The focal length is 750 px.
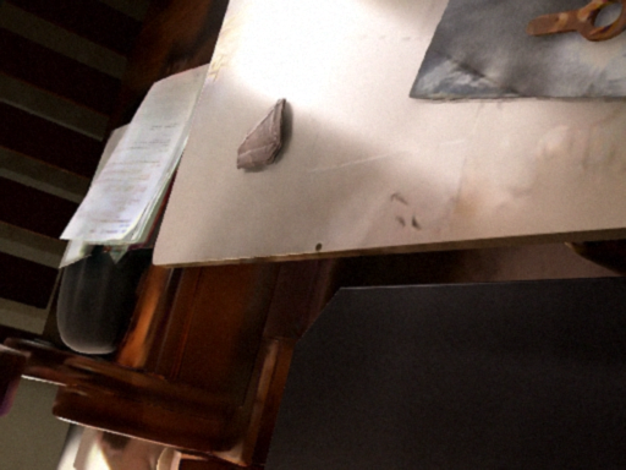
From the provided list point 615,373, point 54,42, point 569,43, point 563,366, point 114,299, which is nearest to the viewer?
point 569,43

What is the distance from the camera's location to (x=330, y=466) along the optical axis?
0.658m

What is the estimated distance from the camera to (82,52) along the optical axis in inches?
74.37

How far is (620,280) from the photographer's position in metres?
0.471

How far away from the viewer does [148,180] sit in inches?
41.30

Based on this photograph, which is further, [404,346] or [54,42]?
[54,42]

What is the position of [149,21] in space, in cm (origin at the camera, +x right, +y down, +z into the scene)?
(-35.7, -46.6, 164.6)

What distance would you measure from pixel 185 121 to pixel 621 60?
864 millimetres

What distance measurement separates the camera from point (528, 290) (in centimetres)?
53.2

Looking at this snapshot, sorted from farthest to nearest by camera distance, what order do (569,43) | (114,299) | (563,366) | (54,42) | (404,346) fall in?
(54,42) → (114,299) → (404,346) → (563,366) → (569,43)

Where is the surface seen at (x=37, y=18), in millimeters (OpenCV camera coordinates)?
(-672, -526, 1836)

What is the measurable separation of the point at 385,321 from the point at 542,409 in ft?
0.640

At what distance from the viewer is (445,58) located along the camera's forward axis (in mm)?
368

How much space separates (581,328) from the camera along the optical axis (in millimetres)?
484

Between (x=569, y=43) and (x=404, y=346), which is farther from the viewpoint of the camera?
(x=404, y=346)

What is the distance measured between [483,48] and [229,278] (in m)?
0.752

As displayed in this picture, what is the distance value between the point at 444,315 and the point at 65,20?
4.271 ft

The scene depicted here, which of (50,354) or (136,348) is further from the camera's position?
(136,348)

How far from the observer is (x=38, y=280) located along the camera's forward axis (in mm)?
1560

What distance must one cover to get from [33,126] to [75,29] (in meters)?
0.233

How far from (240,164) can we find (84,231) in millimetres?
604

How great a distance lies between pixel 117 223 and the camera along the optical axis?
3.396 ft

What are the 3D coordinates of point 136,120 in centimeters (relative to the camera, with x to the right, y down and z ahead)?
(-27.2, -17.6, 116.1)
